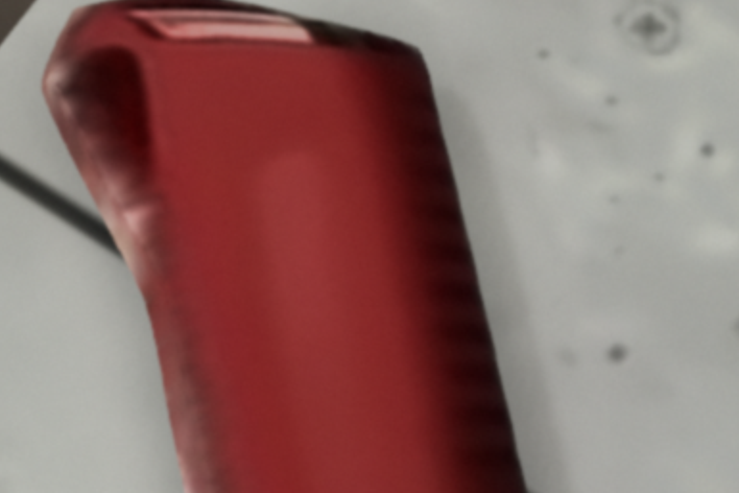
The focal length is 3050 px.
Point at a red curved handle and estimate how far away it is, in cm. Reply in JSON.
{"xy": [375, 321], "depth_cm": 37.9}
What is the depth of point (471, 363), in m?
0.38
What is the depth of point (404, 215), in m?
0.39
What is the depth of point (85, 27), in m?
0.40
